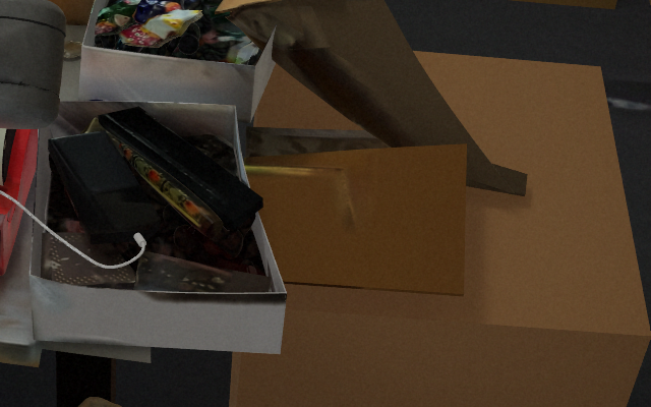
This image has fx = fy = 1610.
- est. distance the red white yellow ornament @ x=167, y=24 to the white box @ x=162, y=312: 44 cm
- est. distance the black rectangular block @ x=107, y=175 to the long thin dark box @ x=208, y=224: 14 cm
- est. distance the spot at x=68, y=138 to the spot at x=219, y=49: 31 cm
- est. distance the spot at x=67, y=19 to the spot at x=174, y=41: 20 cm
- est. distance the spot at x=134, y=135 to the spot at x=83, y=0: 35 cm
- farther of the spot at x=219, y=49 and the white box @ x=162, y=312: the spot at x=219, y=49
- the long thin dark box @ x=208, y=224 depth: 171 cm
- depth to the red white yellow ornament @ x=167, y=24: 196 cm
